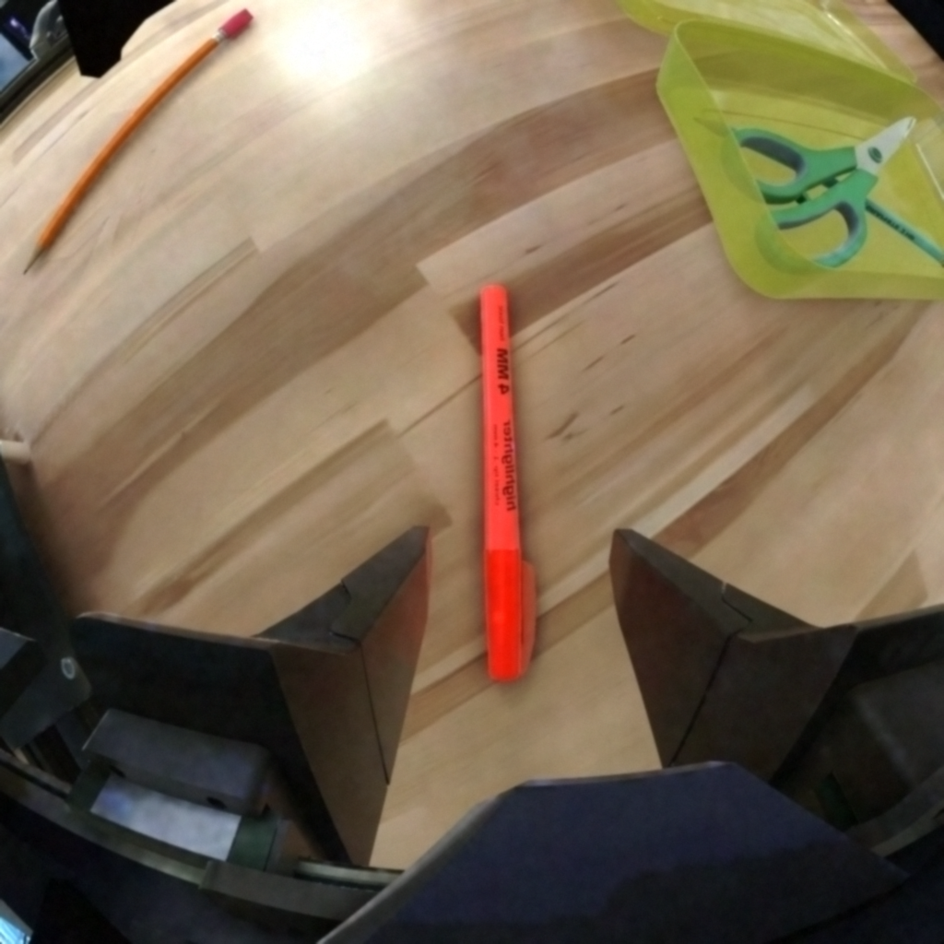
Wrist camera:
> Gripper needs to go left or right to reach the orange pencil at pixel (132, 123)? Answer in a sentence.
Aligning the TCP with the orange pencil at pixel (132, 123) requires a shift to the left.
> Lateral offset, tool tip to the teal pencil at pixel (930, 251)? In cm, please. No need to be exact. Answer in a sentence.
To line the gripper up with the teal pencil at pixel (930, 251), it needs to move 24 cm to the right.
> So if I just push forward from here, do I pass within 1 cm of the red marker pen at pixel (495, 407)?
No.
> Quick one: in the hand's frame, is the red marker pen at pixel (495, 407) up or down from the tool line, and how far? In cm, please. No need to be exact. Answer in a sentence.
The gripper's vertical error to the red marker pen at pixel (495, 407), expressed in its own frame, is 2 cm up.
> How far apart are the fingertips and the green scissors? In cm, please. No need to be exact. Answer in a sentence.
The gap between the jaw tips and the green scissors is about 27 cm.
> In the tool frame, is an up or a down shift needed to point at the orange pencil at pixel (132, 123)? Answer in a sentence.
In gripper coordinates, the vertical direction toward the orange pencil at pixel (132, 123) is up.
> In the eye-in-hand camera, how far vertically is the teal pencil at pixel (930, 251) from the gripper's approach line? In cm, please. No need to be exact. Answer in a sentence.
Aligning the fingers with the teal pencil at pixel (930, 251), as seen in the wrist camera, takes a vertical move of 11 cm up.
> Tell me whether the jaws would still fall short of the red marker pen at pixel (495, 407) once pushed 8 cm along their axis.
No.
